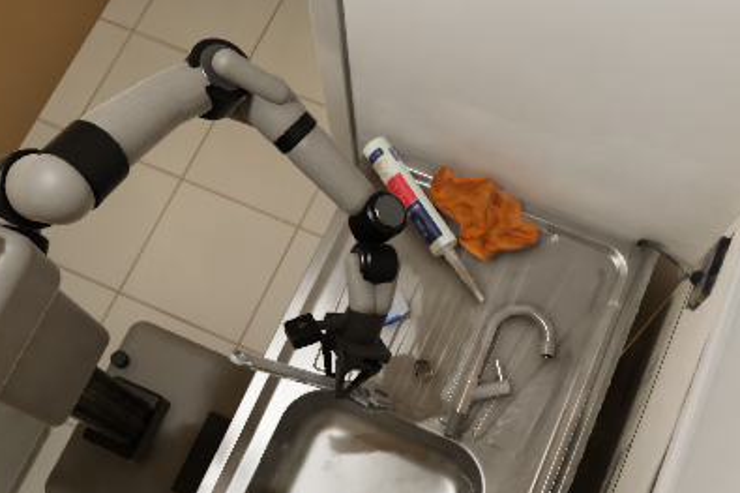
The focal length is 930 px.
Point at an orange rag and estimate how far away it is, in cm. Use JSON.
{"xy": [473, 197], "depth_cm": 154.5}
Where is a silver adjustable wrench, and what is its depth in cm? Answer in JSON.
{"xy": [302, 375], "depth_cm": 128.6}
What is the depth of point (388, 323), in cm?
151.7
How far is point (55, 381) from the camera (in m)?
1.31
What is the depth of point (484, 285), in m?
1.54
